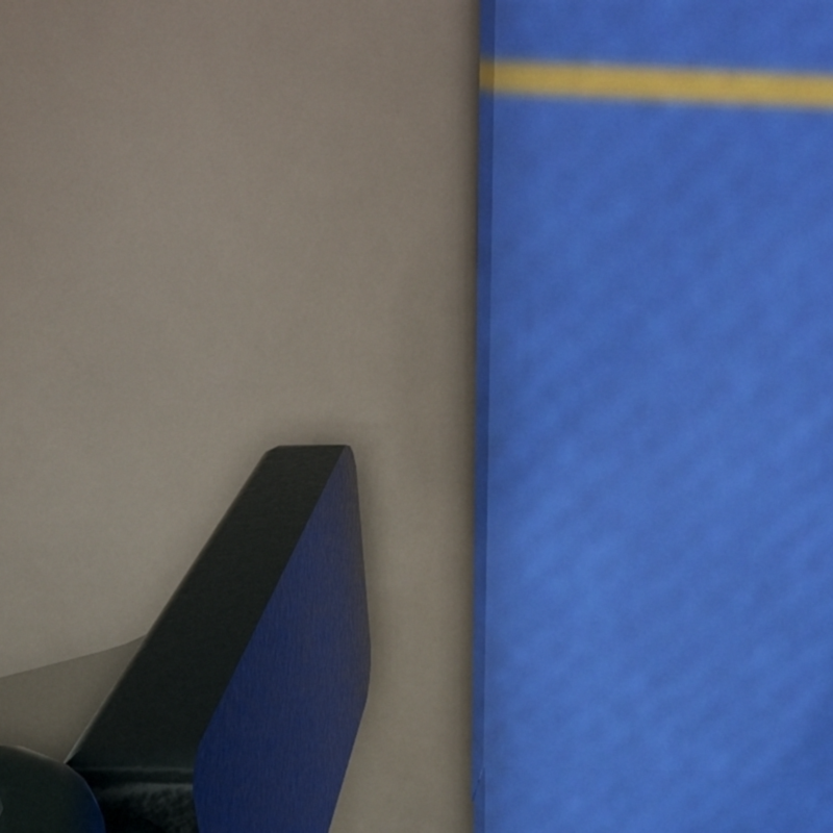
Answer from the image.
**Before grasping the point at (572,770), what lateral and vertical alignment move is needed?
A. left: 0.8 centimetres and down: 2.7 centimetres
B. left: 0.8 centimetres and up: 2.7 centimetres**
A

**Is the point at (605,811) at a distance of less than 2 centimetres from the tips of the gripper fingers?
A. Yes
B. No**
B

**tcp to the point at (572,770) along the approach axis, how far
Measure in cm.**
0.6 centimetres

